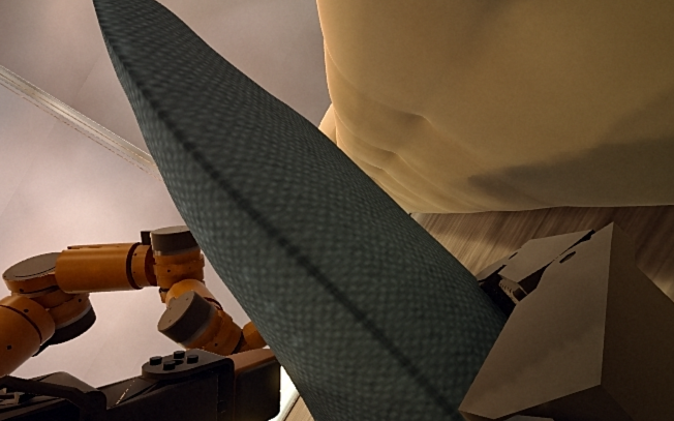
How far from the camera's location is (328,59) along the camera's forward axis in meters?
0.419

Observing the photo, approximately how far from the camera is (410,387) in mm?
104

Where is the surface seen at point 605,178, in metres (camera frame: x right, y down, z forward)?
(0.196, -0.023, 0.254)

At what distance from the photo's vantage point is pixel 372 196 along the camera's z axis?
126mm

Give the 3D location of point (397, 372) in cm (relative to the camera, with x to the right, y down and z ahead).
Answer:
(1.8, 4.9, 10.4)

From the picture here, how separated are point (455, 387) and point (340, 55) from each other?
31.6 cm

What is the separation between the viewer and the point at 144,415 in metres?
0.102

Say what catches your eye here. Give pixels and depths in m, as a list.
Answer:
- blue cushion (391,311): 0.105 m

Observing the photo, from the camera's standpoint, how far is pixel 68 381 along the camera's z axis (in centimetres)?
9.7

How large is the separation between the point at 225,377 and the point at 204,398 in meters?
0.012

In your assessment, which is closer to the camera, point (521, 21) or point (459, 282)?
point (459, 282)

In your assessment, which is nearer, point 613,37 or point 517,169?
point 613,37

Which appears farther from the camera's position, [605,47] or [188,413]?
[605,47]

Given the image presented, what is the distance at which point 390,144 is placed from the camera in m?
0.528

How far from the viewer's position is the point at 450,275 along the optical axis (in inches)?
4.84

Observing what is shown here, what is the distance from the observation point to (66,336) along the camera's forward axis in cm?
81.4

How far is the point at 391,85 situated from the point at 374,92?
48 millimetres
